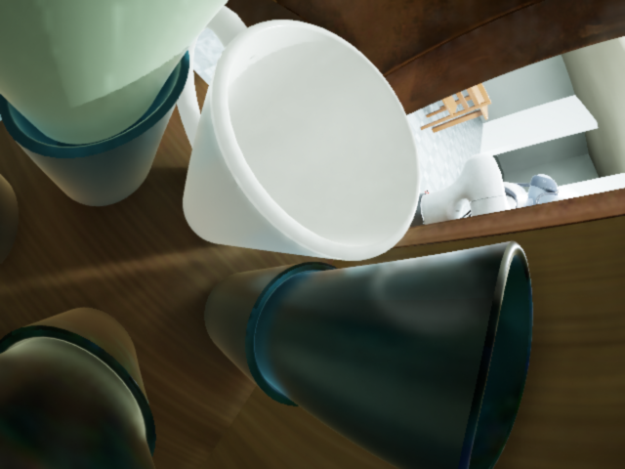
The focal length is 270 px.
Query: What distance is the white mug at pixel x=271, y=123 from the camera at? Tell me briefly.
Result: 13.4 centimeters, roughly.
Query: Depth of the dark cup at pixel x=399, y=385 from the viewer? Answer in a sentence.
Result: The depth is 4.3 centimeters.
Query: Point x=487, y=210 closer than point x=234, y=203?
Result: no
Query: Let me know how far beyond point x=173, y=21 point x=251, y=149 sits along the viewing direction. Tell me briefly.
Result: Estimated 12.0 centimeters.
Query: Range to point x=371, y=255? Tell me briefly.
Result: Looks like 7.9 centimeters.
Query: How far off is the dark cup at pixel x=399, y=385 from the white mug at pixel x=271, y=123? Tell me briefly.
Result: ~13.1 centimeters
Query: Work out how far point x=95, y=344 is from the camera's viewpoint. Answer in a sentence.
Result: It's 6.0 centimeters away.
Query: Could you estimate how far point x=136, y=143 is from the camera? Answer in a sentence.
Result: Its depth is about 7.6 centimeters.
